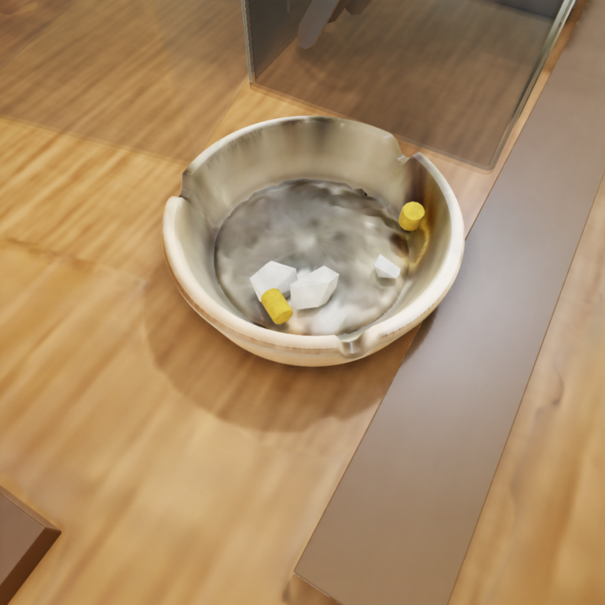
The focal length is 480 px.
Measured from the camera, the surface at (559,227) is 18 centimeters away.
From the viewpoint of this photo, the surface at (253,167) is 18 centimeters away.
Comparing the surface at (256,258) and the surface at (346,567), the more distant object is the surface at (256,258).
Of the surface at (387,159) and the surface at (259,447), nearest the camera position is the surface at (259,447).
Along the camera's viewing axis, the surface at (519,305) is 16 centimeters out.
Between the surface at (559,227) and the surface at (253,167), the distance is 11 centimeters.
